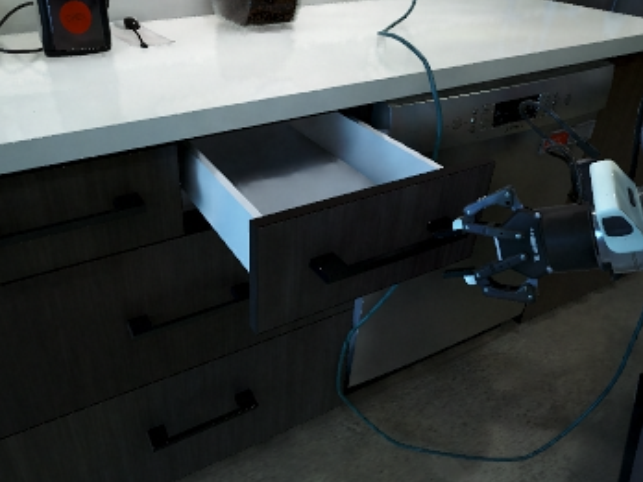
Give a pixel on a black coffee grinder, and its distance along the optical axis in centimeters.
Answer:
(61,34), 87.0 centimeters

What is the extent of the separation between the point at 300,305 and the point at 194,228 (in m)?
0.27

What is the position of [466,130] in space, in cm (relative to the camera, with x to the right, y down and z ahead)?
(26.1, -20.6, 100.9)

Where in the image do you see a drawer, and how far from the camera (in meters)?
[239,397], 1.090 meters

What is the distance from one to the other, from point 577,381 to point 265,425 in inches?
34.23

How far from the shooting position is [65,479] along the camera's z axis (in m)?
0.95

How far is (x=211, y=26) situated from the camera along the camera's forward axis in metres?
1.14

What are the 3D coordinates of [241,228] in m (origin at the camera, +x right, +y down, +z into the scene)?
(-0.107, -0.017, 0.685)

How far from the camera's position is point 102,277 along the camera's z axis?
2.557 ft

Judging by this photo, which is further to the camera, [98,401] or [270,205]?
[98,401]

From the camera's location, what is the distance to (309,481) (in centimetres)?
121.6

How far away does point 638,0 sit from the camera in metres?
1.85

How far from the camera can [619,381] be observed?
1550 mm

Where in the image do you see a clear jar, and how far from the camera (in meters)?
(242, 0), 1.081 meters

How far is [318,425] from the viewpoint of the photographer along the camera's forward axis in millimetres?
1337

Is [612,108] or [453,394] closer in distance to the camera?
[612,108]

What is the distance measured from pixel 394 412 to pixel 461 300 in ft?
1.08

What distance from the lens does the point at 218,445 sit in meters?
1.16

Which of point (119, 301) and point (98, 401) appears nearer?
point (119, 301)

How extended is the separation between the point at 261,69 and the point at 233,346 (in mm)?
516
